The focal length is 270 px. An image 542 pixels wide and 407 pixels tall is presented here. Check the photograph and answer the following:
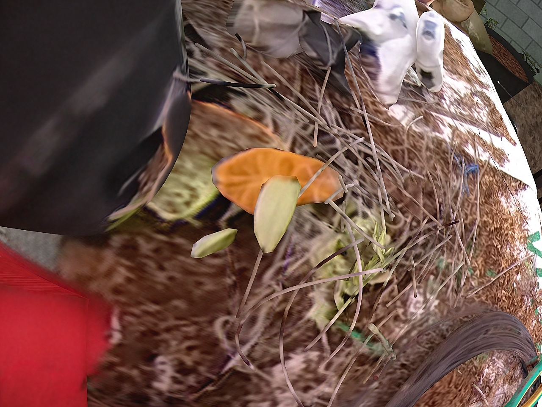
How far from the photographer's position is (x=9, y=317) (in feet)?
0.322

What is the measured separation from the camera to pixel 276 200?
0.171 meters

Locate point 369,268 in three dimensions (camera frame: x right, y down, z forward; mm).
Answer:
(87, 57, 223)

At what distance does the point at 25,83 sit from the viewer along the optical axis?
0.205 ft

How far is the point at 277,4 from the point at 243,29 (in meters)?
0.046

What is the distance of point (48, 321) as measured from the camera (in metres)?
0.135

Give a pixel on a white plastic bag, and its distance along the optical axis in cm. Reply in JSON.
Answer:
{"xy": [401, 48], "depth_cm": 28.7}

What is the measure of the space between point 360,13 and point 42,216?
1.332 ft

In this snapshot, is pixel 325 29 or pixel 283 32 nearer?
pixel 283 32

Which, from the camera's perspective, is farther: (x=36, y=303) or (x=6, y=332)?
(x=36, y=303)

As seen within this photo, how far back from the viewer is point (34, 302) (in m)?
0.123

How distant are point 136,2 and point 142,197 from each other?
148 millimetres

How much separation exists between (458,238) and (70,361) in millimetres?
390

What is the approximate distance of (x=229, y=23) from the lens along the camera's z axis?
22.8cm

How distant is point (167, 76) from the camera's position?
5.94 inches

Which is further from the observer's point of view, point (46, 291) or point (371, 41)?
point (371, 41)

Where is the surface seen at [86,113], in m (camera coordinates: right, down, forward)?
(-0.086, -0.042, 0.101)

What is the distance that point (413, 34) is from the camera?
10.96 inches

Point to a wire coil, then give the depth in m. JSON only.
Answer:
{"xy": [462, 340], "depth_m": 0.197}
